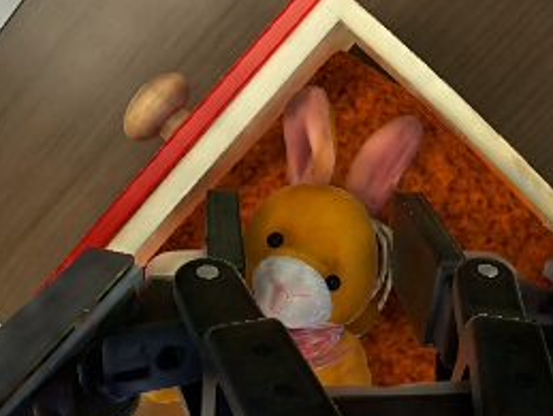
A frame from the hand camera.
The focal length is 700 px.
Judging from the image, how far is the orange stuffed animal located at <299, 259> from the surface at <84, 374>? Somewhere around 5.6cm.
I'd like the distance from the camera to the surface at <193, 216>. It's roughly 19.6cm from the lens.
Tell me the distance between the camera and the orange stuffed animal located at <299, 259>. Somewhere near 15.5cm.
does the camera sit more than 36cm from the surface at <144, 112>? no
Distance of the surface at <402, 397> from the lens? About 10.0cm.
